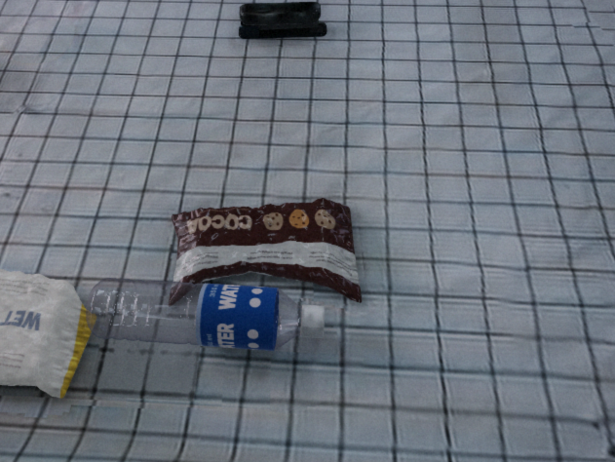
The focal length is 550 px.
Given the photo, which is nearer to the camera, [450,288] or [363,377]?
[363,377]

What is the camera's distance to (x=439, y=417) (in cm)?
51.5

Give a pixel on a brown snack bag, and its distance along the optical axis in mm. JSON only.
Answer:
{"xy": [241, 249], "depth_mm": 580}

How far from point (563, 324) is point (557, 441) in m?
0.115

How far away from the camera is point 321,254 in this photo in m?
0.576

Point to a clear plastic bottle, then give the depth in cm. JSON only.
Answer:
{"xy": [137, 312], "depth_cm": 50.3}

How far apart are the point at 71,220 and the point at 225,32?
13.80 inches

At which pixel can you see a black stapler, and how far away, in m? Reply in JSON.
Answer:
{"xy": [309, 25], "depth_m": 0.759}

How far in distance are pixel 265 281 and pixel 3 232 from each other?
0.308m

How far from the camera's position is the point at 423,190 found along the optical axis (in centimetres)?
64.0

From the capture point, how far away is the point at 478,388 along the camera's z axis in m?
0.529

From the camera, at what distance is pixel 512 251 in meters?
0.601

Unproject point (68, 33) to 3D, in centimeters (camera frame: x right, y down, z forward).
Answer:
(-34.7, -28.7, 77.4)

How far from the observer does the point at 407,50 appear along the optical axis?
2.480 feet

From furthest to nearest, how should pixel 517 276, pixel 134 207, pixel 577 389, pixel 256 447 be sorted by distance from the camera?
pixel 134 207 > pixel 517 276 > pixel 577 389 > pixel 256 447

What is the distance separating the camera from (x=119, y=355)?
54.0 cm

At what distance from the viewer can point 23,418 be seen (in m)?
0.508

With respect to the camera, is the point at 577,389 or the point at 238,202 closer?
the point at 577,389

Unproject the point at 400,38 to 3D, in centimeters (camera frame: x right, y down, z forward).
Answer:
(12.9, -27.0, 76.7)

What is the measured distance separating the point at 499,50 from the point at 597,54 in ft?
0.424
